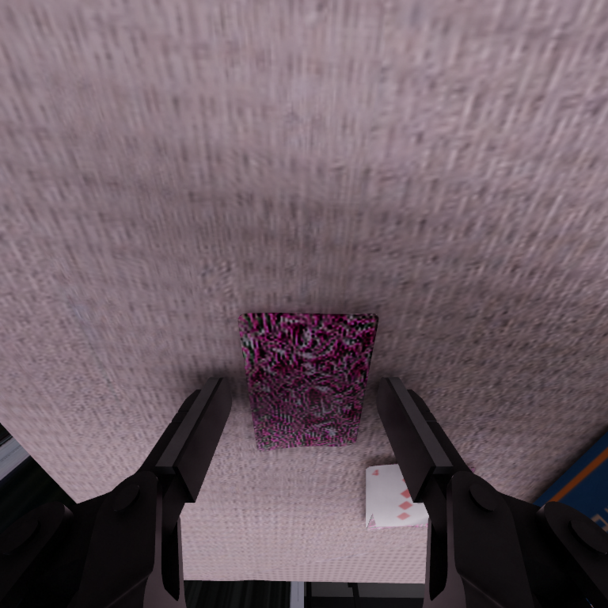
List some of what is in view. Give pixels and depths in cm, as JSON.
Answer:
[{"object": "pink card", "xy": [322, 396], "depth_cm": 9.4}]

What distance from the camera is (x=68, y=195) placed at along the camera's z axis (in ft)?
0.203

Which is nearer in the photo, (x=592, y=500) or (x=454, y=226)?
(x=454, y=226)

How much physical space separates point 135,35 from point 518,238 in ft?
0.419

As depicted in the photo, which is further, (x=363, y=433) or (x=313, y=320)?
(x=363, y=433)

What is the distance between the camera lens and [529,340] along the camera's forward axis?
0.277ft

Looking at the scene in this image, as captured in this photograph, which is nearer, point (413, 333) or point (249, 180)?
point (249, 180)

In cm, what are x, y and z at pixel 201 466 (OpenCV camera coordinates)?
(-3.7, 5.9, 6.8)

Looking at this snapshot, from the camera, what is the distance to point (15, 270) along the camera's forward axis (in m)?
0.072

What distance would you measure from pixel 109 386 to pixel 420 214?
0.160 metres

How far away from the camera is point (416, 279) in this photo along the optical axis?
2.88 inches

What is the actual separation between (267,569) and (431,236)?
1.168 ft

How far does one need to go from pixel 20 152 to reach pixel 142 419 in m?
0.122

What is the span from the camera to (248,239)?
6.7 centimetres

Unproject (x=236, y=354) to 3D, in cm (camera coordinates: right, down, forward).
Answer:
(-3.2, 2.3, 8.8)

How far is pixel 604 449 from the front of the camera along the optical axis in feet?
0.354

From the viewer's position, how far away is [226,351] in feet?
0.287

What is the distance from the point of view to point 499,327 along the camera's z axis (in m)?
0.082
